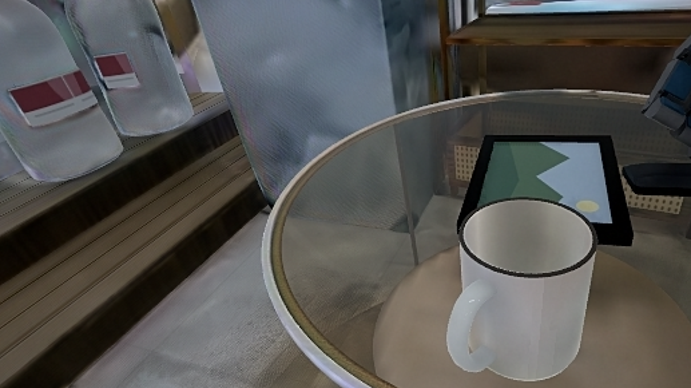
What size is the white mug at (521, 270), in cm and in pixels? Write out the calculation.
True span ≈ 11.7 cm
Endpoints: (504, 376), (534, 198)
Apparent span = √((534 - 504)² + (376 - 198)²) = 181 px
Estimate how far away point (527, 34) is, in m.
1.038
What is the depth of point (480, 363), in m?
0.260
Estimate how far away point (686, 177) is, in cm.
38.9
